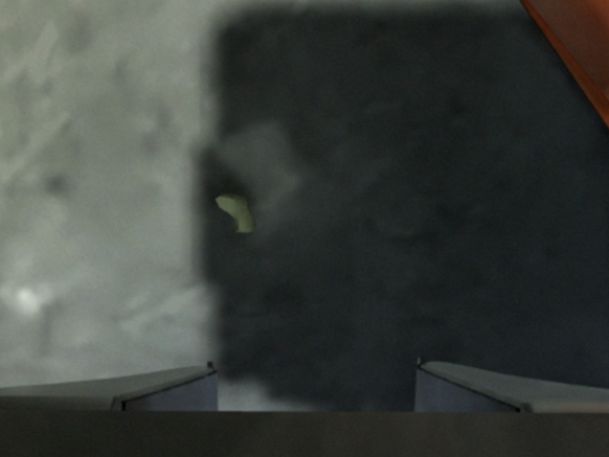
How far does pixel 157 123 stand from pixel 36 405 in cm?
10.4

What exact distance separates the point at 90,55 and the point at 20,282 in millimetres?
43

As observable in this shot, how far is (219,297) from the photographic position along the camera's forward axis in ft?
0.681

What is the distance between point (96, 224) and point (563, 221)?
0.082 meters

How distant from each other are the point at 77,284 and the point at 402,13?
0.243 ft

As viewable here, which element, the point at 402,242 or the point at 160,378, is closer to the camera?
the point at 160,378

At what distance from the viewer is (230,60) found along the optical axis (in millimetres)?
196

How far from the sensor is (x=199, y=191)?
0.664 feet

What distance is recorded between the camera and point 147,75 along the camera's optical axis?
19.7cm

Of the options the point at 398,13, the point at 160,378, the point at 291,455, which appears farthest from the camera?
the point at 398,13

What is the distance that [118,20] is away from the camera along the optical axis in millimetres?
194

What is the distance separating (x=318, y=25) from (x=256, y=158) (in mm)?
25

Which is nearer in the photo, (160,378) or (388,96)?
(160,378)

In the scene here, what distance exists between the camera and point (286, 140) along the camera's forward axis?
0.200 metres

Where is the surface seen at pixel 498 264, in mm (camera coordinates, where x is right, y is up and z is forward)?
(34, -6, 207)

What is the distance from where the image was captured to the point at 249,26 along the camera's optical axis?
19.5cm

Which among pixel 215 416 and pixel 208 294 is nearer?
pixel 215 416

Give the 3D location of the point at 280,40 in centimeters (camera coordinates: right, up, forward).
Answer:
(-0.4, 3.2, 19.5)

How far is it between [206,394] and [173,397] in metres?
0.026

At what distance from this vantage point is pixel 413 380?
213 mm

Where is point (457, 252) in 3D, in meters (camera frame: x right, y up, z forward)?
(0.027, -0.004, 0.206)

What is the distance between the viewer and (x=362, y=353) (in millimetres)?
211

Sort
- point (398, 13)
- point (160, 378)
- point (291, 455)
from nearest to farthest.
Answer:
1. point (291, 455)
2. point (160, 378)
3. point (398, 13)
